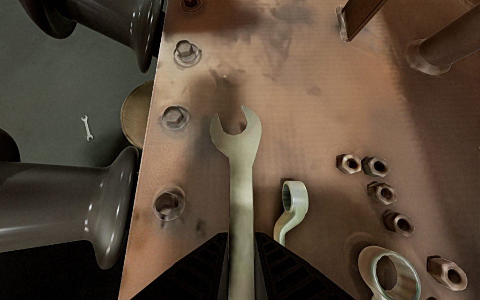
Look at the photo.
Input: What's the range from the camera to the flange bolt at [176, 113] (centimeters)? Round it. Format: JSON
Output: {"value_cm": 12}
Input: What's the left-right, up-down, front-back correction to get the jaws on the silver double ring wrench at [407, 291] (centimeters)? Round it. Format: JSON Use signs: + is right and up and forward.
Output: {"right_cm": 10, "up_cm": -3, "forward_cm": 2}
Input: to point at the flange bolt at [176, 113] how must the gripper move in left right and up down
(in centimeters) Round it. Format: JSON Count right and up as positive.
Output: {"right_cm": -5, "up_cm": 8}
